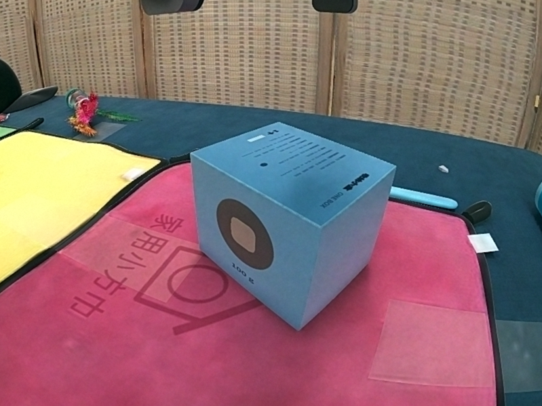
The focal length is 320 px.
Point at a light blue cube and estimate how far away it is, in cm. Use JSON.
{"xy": [303, 226], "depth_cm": 11.6}
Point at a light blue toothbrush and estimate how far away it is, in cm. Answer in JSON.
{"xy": [418, 194], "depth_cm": 24.0}
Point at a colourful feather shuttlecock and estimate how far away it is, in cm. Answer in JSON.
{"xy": [85, 107], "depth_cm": 45.5}
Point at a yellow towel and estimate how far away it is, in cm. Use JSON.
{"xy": [3, 205], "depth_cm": 24.9}
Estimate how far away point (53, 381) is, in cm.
11.1
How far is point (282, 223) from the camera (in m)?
0.125
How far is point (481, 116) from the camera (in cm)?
53.4
